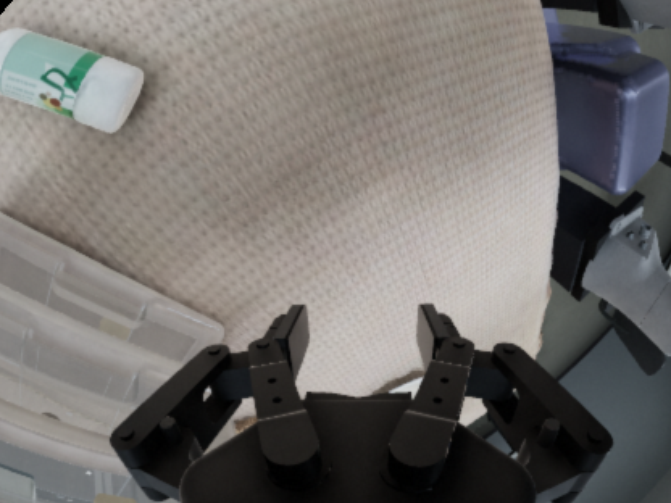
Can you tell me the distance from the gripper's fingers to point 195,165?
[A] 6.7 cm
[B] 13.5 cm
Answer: B
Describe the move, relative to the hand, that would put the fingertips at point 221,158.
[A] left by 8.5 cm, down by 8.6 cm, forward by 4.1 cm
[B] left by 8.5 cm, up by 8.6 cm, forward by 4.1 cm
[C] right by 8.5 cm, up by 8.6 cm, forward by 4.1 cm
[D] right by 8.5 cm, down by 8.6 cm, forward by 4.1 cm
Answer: B
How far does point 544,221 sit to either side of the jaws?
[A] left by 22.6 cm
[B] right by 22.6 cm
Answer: B
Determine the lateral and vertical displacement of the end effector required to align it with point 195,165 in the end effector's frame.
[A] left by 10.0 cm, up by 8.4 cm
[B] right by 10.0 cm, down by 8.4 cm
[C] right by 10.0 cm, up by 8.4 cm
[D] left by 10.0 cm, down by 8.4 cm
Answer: A
